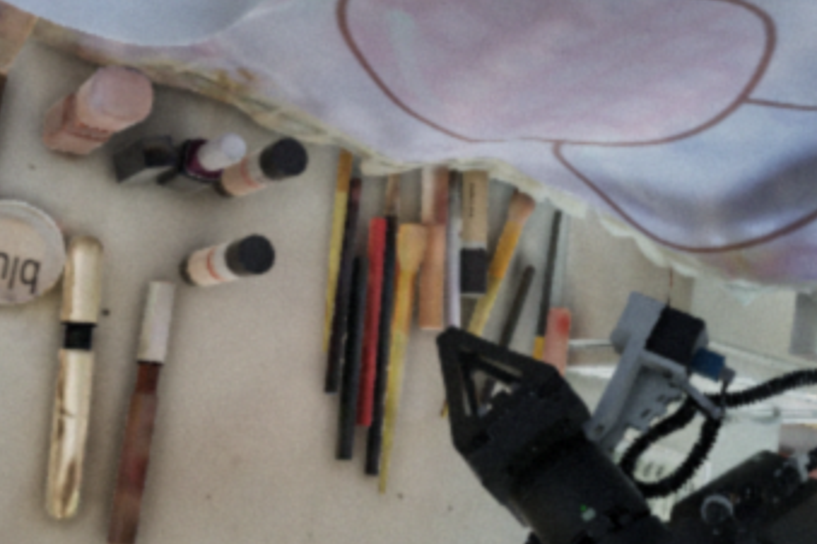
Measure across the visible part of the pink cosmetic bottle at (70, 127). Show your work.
Physical size ≈ 2.7 cm
Edges: (50, 106), (91, 149)
Size in pixels = √((91 - 50)² + (149 - 106)²) = 59 px
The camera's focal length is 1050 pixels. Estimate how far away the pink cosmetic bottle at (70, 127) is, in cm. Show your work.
Depth = focal length · physical size / size in pixels = 1050 · 2.7 / 59 = 48.1 cm
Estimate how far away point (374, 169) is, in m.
0.618
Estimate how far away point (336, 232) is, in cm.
61.5
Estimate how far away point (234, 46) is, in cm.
51.3
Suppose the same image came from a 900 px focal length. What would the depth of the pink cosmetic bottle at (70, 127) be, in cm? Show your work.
Depth = focal length · physical size / size in pixels = 900 · 2.7 / 59 = 41.2 cm
